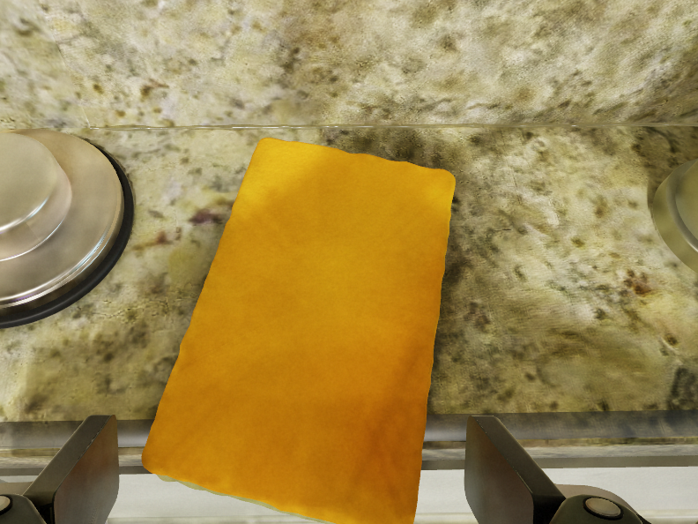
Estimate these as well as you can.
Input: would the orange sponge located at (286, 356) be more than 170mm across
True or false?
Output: False
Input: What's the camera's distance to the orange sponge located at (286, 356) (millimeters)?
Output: 150mm
